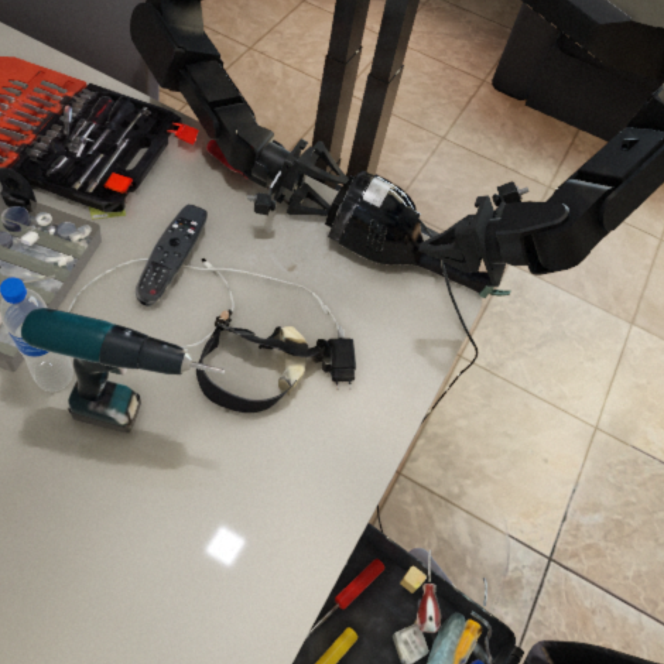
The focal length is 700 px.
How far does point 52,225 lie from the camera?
1.112 m

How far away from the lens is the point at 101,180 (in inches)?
45.67

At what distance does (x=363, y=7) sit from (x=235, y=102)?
12.86 inches

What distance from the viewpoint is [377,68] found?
132.7 cm

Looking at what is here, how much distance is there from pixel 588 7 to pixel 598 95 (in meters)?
1.924

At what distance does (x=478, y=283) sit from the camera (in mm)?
1155

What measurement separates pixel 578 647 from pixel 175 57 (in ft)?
3.772

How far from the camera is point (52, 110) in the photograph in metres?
1.238

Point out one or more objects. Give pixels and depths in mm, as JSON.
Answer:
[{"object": "teal cordless drill", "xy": [91, 351], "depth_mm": 787}, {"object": "black strap", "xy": [294, 356], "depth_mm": 1016}, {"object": "socket tool case", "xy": [10, 116], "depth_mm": 1216}, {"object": "black plug charger", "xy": [346, 362], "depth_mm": 1043}]

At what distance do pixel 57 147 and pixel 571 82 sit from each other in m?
2.128

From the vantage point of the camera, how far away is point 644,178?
32.64 inches

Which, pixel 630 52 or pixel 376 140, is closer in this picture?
pixel 630 52

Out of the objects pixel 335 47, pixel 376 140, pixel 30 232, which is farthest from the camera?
pixel 376 140

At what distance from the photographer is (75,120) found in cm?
123.1

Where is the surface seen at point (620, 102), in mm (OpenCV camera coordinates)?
(1092, -869, 2627)

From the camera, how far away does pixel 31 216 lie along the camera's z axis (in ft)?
3.665

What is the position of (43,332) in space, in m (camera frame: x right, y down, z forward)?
(-0.325, 0.001, 0.784)

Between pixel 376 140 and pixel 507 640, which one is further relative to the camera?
pixel 376 140
